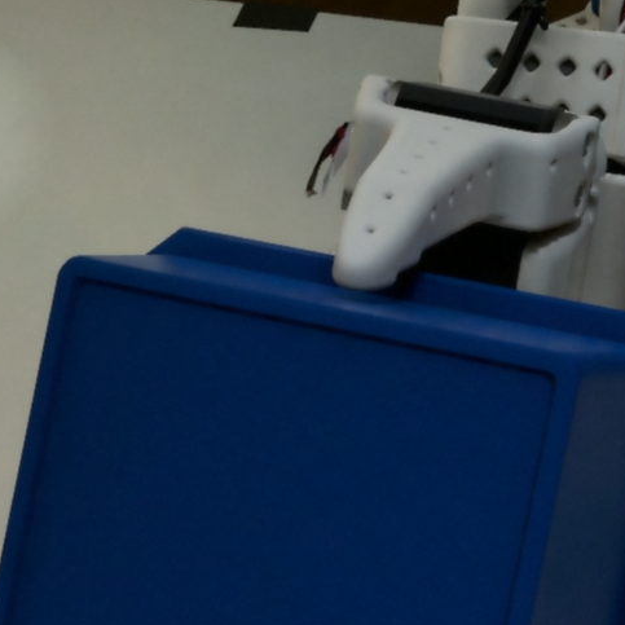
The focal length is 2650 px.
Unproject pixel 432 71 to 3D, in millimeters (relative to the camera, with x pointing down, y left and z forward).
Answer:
(-77, -39, 849)

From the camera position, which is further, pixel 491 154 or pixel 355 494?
pixel 491 154

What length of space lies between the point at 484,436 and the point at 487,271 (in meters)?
0.095

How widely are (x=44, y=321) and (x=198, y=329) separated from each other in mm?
267

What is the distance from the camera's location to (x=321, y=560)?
1.409ft

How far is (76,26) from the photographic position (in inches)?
34.90

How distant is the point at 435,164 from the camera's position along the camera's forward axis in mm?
476

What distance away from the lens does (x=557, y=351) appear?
0.417 meters

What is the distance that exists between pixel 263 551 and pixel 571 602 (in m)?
0.051

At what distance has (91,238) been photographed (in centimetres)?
74.6

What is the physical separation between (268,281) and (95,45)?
1.381 feet

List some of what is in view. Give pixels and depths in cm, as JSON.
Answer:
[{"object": "blue box", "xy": [280, 549], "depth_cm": 43.2}]

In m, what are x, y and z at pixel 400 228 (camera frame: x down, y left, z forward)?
(-0.015, -0.015, 0.457)

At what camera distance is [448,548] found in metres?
0.421

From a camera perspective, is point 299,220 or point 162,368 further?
point 299,220

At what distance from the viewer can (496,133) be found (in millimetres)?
498

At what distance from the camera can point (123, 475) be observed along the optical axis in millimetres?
444

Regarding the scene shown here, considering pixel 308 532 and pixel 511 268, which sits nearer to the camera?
pixel 308 532
